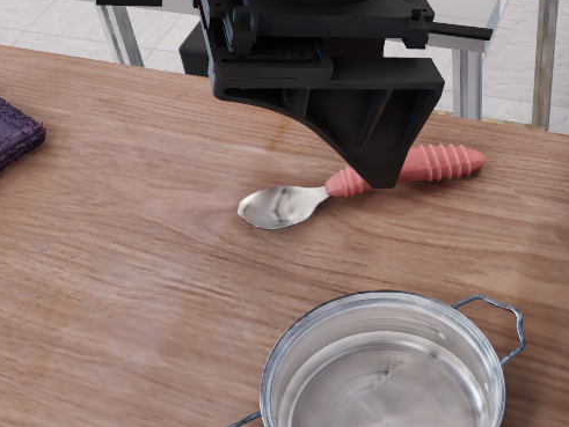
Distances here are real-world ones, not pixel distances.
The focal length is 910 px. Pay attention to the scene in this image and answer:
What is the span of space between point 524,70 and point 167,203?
1.155m

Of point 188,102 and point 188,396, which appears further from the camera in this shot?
point 188,102

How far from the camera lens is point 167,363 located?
43.8 cm

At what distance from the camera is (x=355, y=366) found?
42.2 centimetres

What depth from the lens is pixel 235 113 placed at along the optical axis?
1.845ft

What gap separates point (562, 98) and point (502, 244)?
3.581 feet

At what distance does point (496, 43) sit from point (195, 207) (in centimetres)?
121.0

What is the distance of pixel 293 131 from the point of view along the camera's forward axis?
1.783ft

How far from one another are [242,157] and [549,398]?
0.223m

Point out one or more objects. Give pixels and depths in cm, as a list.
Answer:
- spoon (286,199): 50.1 cm
- silver metal pot (383,369): 41.8 cm

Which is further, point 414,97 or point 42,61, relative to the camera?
point 42,61

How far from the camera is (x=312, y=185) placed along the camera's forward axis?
20.04 inches

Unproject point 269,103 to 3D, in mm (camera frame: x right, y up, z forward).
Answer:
(-6, 47, 386)

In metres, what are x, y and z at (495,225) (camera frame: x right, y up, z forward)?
(0.108, -0.006, 0.470)

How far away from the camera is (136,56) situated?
0.892 m

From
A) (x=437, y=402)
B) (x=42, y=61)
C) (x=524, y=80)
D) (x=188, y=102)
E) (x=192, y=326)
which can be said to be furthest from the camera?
(x=524, y=80)

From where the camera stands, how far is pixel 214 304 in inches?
18.07

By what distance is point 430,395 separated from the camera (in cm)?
40.6
